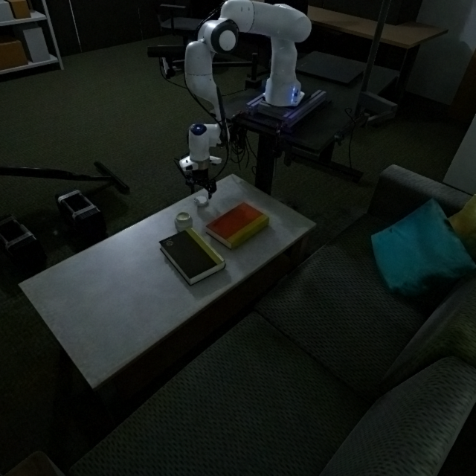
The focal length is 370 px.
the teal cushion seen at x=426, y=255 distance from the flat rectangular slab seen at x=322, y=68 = 1.44 metres
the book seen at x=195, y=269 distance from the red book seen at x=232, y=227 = 0.28 metres
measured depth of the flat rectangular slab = 2.26 metres
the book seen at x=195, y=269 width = 0.17 metres
